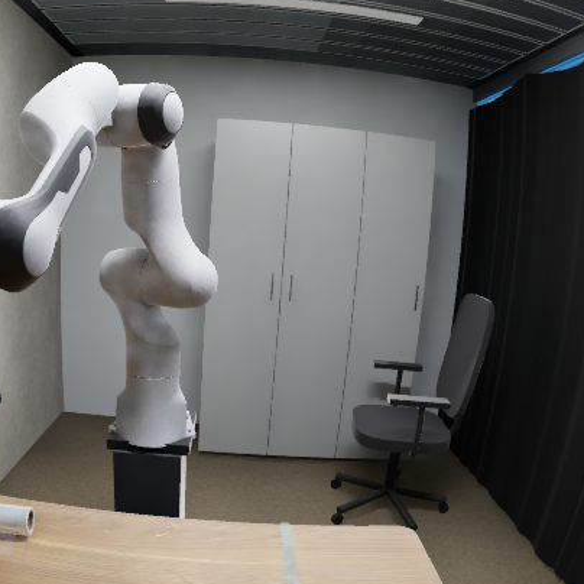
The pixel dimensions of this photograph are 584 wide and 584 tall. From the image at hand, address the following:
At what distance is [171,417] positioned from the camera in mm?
1000

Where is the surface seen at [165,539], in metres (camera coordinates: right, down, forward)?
(-0.182, 0.365, 0.690)

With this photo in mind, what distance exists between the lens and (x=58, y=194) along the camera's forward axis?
55.1 cm

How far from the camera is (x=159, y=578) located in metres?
0.597

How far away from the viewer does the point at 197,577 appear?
24.10 inches

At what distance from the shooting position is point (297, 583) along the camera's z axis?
24.56 inches

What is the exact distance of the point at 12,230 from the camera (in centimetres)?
47.5

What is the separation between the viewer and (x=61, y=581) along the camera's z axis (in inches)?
21.67

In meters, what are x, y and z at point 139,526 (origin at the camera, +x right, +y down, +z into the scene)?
(-0.229, 0.358, 0.714)

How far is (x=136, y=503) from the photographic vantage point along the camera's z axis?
98.6 cm

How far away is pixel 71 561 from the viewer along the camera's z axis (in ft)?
1.959
